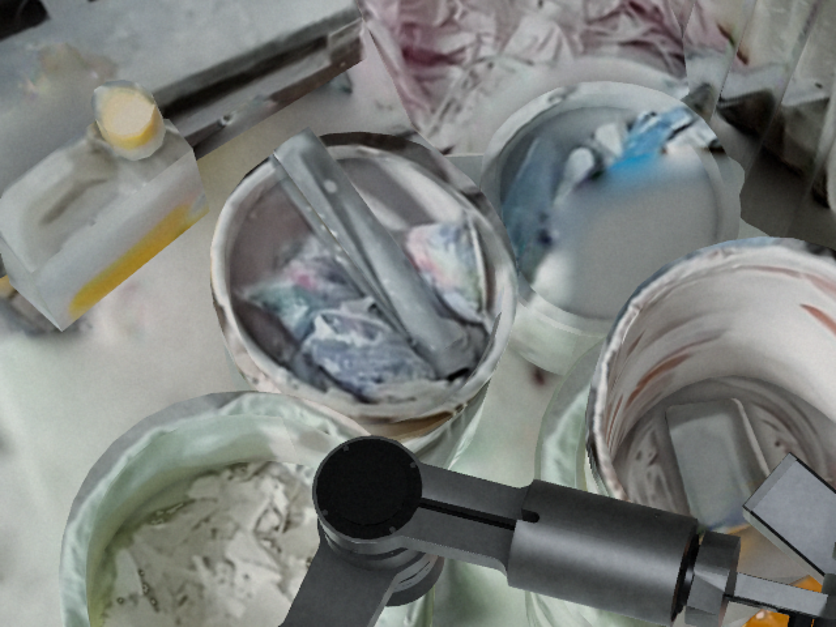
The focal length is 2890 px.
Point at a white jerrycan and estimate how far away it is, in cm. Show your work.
Location: (62, 269)
Edge pixels: (5, 270), (177, 130)
Apparent size = √((177 − 5)² + (270 − 130)²) = 222 px
Physical size ≈ 19.2 cm
Distance = focal length × physical size ÷ apparent size = 2890 × 19.2 ÷ 222 = 249.9 cm
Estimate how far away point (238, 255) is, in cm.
247.0
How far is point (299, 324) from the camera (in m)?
2.433
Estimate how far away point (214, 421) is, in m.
2.237
